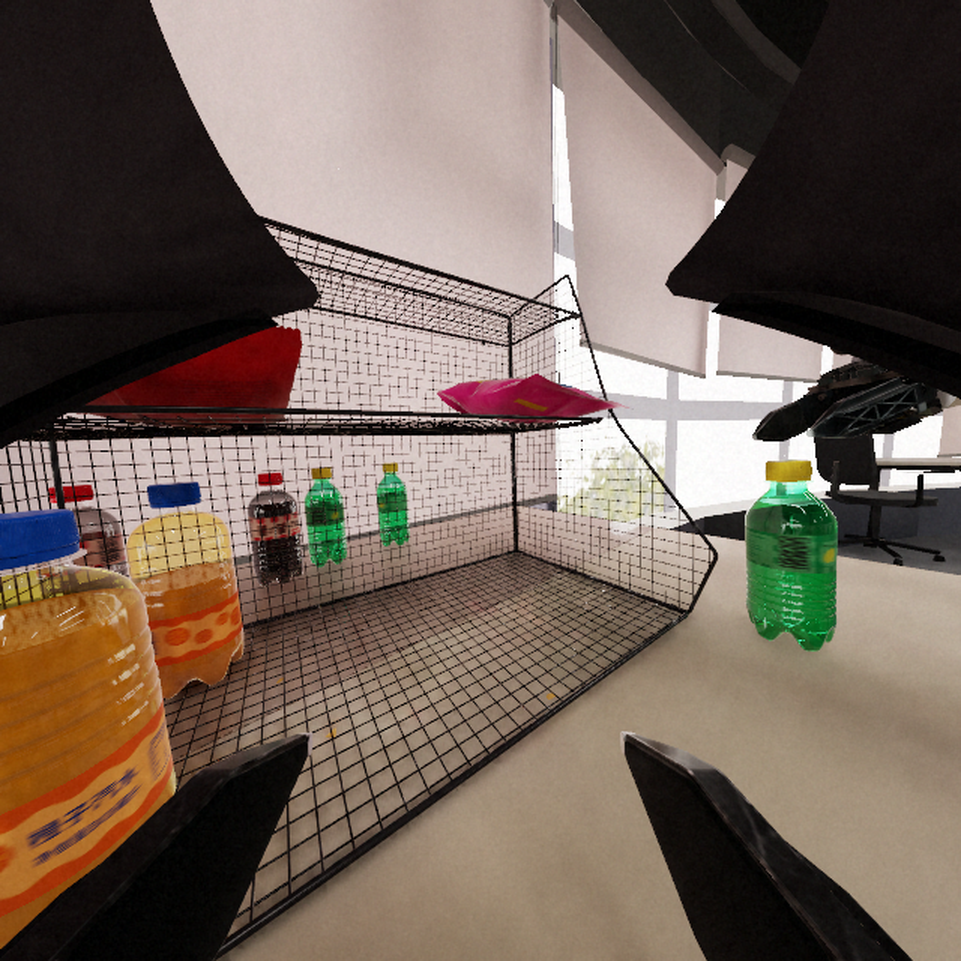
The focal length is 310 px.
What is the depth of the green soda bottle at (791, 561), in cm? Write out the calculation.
True span ≈ 12.8 cm
Opposite edges: (791, 482), (791, 633)
Span in pixels = 633 - 482 = 151 px
Distance = focal length · true span / span in pixels = 310 · 12.8 / 151 = 26.3 cm
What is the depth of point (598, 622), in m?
0.32
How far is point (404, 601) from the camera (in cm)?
37.9
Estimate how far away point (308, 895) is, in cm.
12.9
